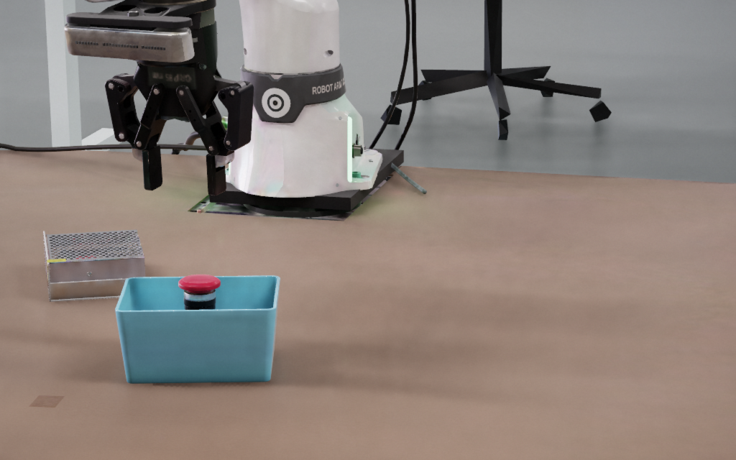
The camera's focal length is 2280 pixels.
Question: Let me know the depth of the blue box at pixel [168, 351]. [centimetres]
Answer: 203 centimetres.

Question: Checking: how far is the red button at pixel [201, 288] from my camera right now (centimetres)?
Answer: 206 centimetres.

Question: Say the depth of the spot at [310, 121]. [centimetres]
Answer: 259 centimetres.

Question: please estimate depth for the silver power supply at pixel [70, 266]
[centimetres]
Answer: 229 centimetres.

